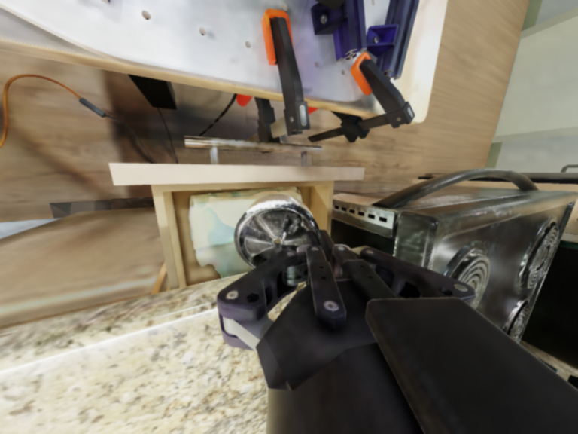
Verify: the stove coil at (533, 274) has smaller depth from the camera than the point at (96, 291). Reply YES or NO. -> NO
So how far is the drawer at (176, 195) from the point at (205, 162)? In m, please. Leave out the unit. -> 0.735
Which sits in front relative to the camera, the drawer at (176, 195) or the point at (131, 84)? -> drawer at (176, 195)
Tell me the distance from the camera to the point at (205, 162). In m, please. Leave out the unit. -> 0.893
Camera distance of the point at (158, 137)? In m, please. Leave out the unit. -> 0.793
